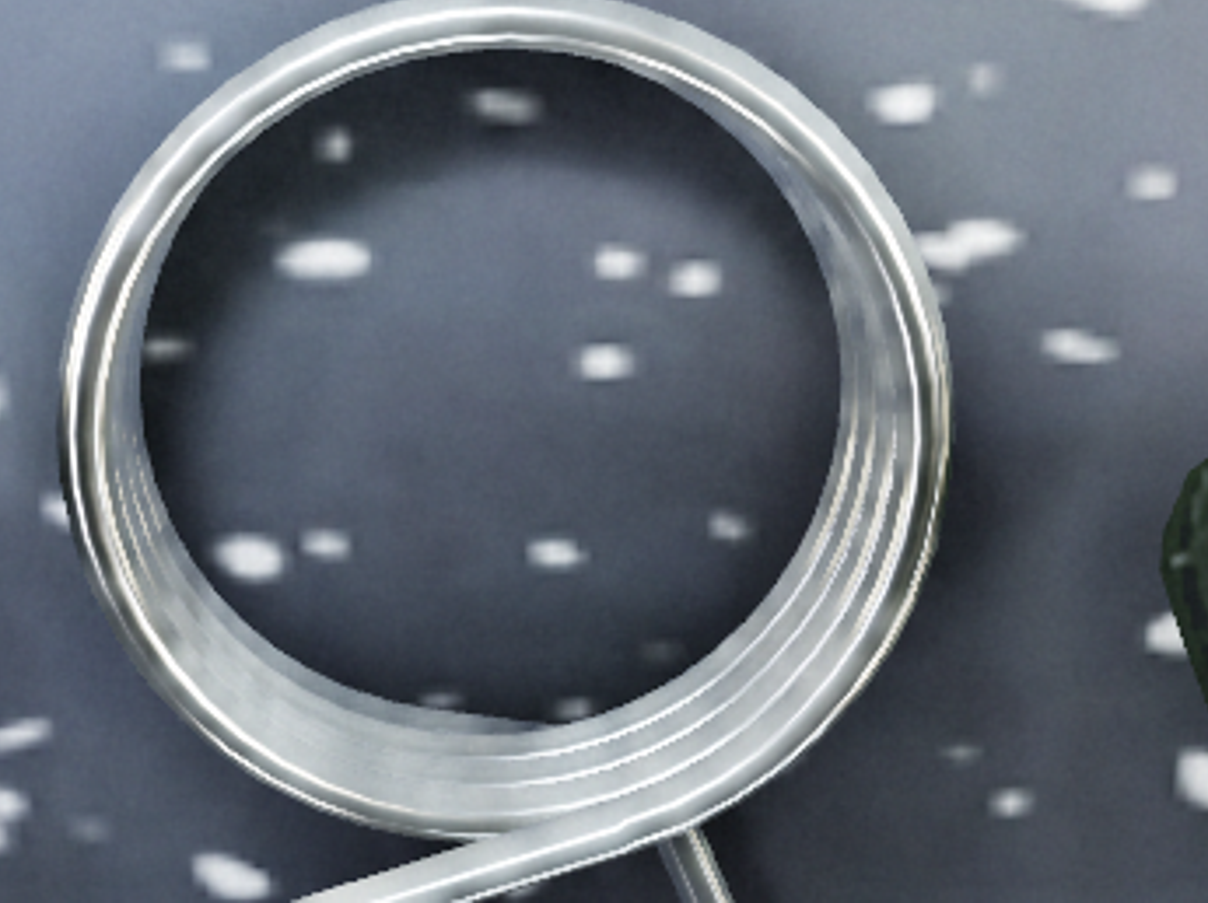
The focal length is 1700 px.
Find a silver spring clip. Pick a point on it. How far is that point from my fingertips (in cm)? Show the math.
Where the fingertips would meet: at (530, 417), depth: about 10.9 cm
Silver spring clip: at (884, 547), depth: about 11.1 cm
Forward = object depth - fingertip depth = 11.1 - 10.9 = 0.2 cm
Right of the fingertips: about 2.3 cm
Down from the fingertips: about 0.9 cm
Straight-line distance = sqrt(forward^2 + right^2 + down^2) = sqrt(0.2^2 + 2.3^2 + 0.9^2) = 2.5 cm
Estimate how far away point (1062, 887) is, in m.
0.138
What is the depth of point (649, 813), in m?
0.113
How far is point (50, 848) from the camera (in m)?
0.135
